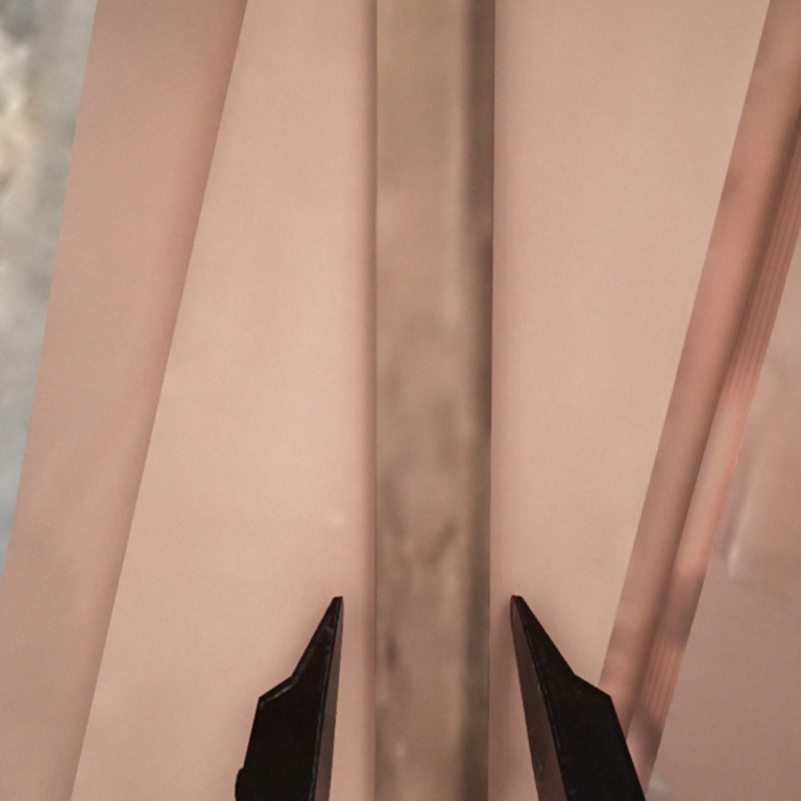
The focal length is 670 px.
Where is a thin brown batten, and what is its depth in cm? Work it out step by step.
Pixel: (423, 58)
Edges: (375, 400), (492, 400)
Apparent size = 492 − 375 = 117 px
True size ≈ 2.5 cm
Distance = focal length × true size ÷ apparent size = 670 × 2.5 ÷ 117 = 14.3 cm
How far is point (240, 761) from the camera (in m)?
0.158
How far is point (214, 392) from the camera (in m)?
0.156
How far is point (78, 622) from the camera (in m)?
0.179
